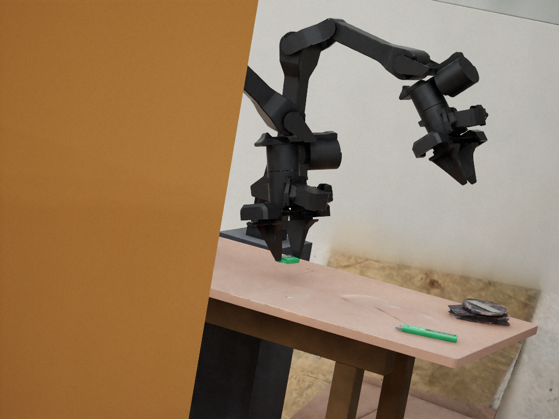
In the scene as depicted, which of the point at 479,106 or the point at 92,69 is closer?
the point at 92,69

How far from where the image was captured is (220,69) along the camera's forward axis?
1685mm

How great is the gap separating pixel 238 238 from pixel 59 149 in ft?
6.106

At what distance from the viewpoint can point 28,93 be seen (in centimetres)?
140.5

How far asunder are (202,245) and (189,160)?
0.363ft

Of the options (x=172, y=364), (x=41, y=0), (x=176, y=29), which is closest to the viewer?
(x=41, y=0)

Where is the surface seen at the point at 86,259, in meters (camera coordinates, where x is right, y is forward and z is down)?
(-0.177, 1.548, 0.046)

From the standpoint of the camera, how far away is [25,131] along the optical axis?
1.415 metres

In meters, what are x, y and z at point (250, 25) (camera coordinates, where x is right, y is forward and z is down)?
(-0.029, 1.720, -0.187)

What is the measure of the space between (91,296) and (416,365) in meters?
2.205

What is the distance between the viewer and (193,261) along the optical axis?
1.731 metres

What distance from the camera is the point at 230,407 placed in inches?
132.33

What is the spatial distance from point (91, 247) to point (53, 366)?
114 mm

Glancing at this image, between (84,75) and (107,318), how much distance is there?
0.259m

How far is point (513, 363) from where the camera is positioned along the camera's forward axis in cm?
363.1

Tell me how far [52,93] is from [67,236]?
0.144m

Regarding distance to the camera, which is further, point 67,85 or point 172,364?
point 172,364

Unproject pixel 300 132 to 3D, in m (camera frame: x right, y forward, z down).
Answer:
(0.036, 2.926, -0.134)

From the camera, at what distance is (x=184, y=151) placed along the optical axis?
5.452 ft

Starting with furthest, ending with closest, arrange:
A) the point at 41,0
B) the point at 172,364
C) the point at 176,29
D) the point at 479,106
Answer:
the point at 479,106 → the point at 172,364 → the point at 176,29 → the point at 41,0

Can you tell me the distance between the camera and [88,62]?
1.474 metres

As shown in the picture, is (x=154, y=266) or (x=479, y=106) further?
(x=479, y=106)

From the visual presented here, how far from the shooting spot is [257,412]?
337.2 cm
